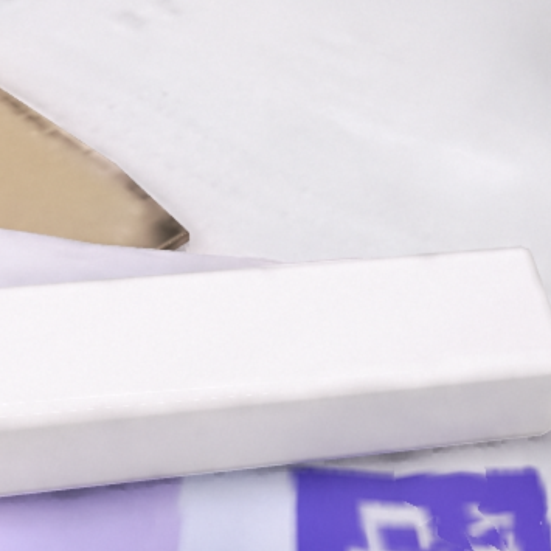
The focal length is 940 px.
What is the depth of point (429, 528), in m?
0.144
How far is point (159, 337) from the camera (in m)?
0.136
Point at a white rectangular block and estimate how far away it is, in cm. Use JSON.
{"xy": [404, 384], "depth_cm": 13.6}
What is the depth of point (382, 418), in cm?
14.1
